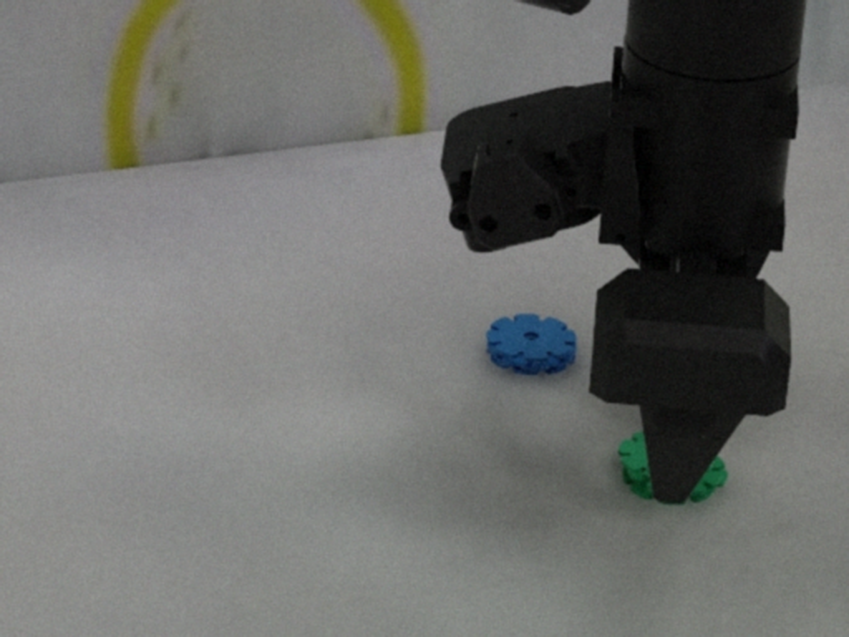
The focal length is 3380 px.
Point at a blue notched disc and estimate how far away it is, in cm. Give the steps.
Pixel: (516, 329)
Edge pixels: (486, 337), (576, 337)
Span in pixels = 576 - 486 = 90 px
True span ≈ 3.4 cm
Depth = focal length * true span / span in pixels = 3380 * 3.4 / 90 = 127.7 cm
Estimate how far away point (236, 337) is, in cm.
125.1
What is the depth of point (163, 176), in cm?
136.2
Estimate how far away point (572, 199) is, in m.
1.090
